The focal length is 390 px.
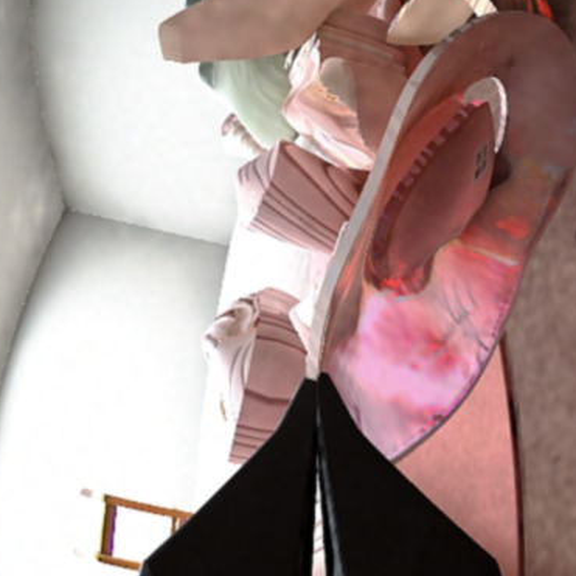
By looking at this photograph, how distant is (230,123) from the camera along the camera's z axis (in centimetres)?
168.7

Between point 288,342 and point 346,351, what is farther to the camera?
point 288,342

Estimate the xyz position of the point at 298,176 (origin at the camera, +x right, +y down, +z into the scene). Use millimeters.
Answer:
(16, -172, 589)

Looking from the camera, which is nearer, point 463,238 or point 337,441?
point 337,441

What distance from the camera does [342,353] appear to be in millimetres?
155

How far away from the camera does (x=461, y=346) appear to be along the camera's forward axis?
168mm

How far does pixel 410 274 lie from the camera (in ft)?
0.601

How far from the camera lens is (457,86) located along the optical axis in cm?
14.9

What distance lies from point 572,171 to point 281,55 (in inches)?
34.19

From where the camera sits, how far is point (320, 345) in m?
0.097

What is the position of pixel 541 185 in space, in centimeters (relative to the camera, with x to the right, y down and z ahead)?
(15.3, -6.0, 19.7)

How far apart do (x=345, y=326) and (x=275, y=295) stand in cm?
58.2

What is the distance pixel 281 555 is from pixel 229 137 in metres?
1.847

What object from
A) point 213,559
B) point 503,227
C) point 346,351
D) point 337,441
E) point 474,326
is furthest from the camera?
point 503,227

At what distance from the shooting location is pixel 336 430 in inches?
2.92

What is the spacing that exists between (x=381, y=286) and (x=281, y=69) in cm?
90.3

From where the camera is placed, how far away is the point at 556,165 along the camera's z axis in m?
0.186
